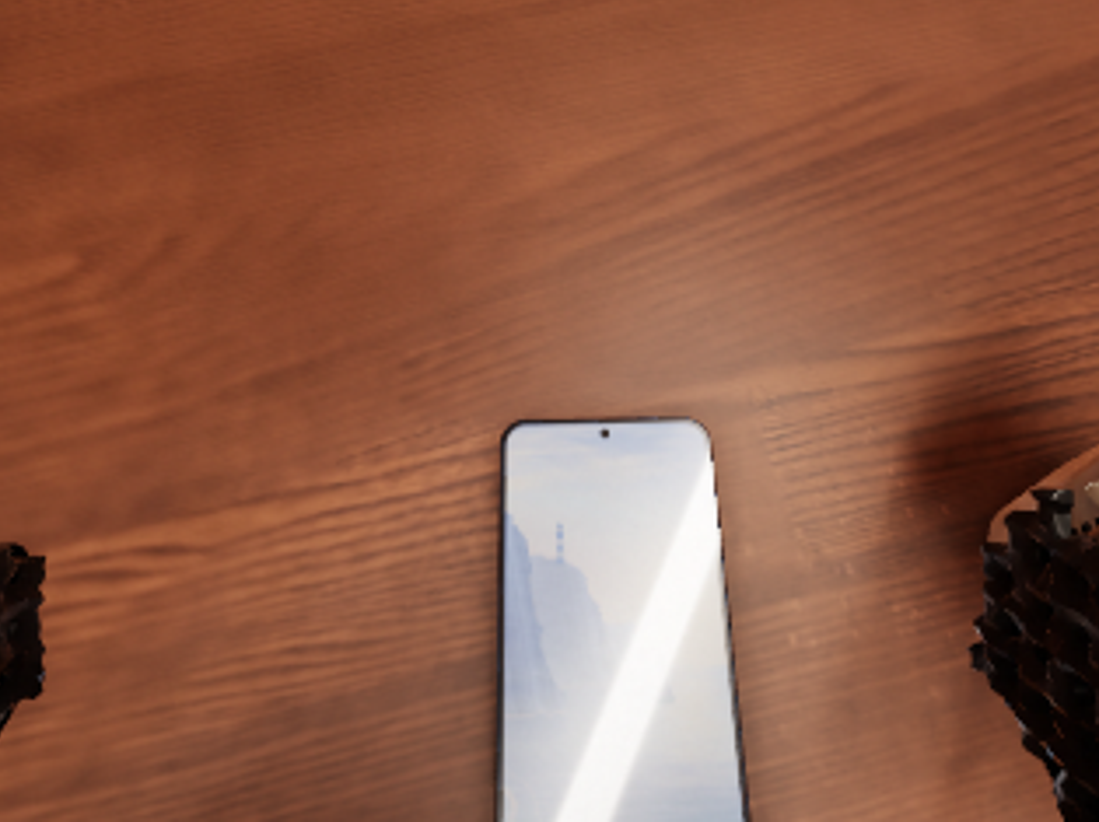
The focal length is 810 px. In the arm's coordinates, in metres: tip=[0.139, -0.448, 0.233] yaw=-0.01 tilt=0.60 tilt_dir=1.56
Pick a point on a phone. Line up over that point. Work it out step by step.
Phone: at (617, 599)
Spot straight below the gripper: (529, 675)
Error right in the picture ≈ 0.029 m
Error up in the picture ≈ 0.023 m
Picture right, in the arm's axes = (cos(yaw), sin(yaw)) = (cos(-0.01), sin(-0.01)) = (1.000, -0.010)
Picture up, in the arm's axes = (-sin(yaw), cos(yaw)) = (0.010, 1.000)
Move = error right · picture right + error up · picture up = 0.029 · (1.000, -0.010) + 0.023 · (0.010, 1.000) = (0.029, 0.023) m
Goal = tip + move = (0.139, -0.448) + (0.029, 0.023) = (0.168, -0.425) m
Length of the move = √(0.029² + 0.023²) = 0.037 m
Lined up to begin with (within 0.02 m)? 0.037 ≥ 0.02, so no
